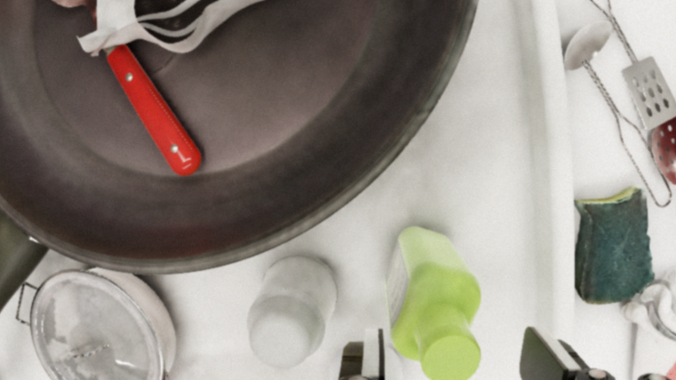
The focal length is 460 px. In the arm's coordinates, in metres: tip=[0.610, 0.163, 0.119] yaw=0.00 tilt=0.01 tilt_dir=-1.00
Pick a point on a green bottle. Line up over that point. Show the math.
Green bottle: pixel (421, 278)
Going straight down, the gripper lands at: (422, 268)
Offset right in the image ≈ -0.011 m
Offset up in the image ≈ 0.021 m (as if seen from straight overhead; perspective puts the point's pixel below the landing spot)
Image right, in the arm's axes = (cos(yaw), sin(yaw)) = (cos(0.00), sin(0.00)) = (1.000, 0.000)
Image up, in the arm's axes = (-sin(yaw), cos(yaw)) = (0.000, 1.000)
Move = offset right × image right + offset up × image up = -0.011 × (1.000, 0.000) + 0.021 × (0.000, 1.000) = (-0.011, 0.021) m
Target = tip + move = (0.610, 0.163) + (-0.011, 0.021) = (0.599, 0.184) m
Distance to move = √((-0.011)² + 0.021²) = 0.024 m
Lined up already (within 0.02 m)? 0.024 ≥ 0.02, so no
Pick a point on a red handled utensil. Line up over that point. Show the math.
Red handled utensil: pixel (179, 162)
Going straight down, the gripper lands at: (422, 268)
Offset right in the image ≈ -0.135 m
Offset up in the image ≈ 0.062 m
Image right, in the arm's axes = (cos(yaw), sin(yaw)) = (cos(0.00), sin(0.00)) = (1.000, 0.000)
Image up, in the arm's axes = (-sin(yaw), cos(yaw)) = (0.000, 1.000)
Move = offset right × image right + offset up × image up = -0.135 × (1.000, 0.000) + 0.062 × (0.000, 1.000) = (-0.135, 0.062) m
Target = tip + move = (0.610, 0.163) + (-0.135, 0.062) = (0.475, 0.225) m
Distance to move = √((-0.135)² + 0.062²) = 0.149 m
Lined up already (within 0.02 m)? 0.149 ≥ 0.02, so no
